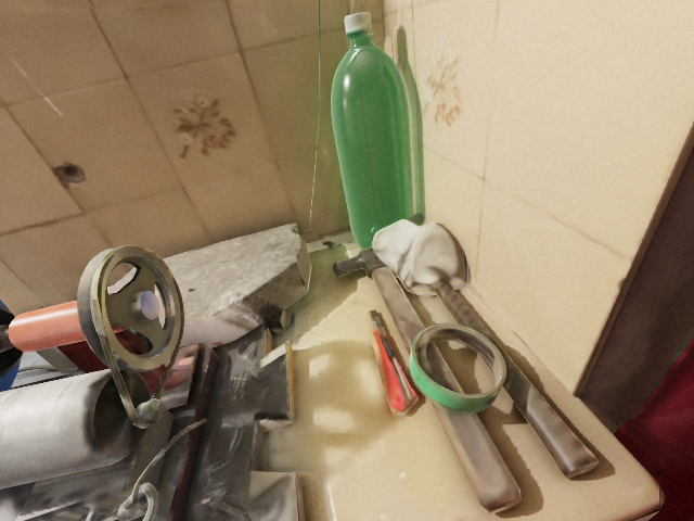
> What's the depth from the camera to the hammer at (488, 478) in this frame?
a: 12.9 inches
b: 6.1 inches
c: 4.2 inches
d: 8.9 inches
d
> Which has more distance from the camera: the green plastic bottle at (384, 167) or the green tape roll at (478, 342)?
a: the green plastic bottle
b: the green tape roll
a
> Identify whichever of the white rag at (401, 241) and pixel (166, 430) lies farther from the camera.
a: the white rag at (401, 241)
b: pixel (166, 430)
a
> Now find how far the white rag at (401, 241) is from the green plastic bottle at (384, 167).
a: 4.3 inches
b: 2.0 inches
a
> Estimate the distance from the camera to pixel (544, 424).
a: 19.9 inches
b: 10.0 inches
b
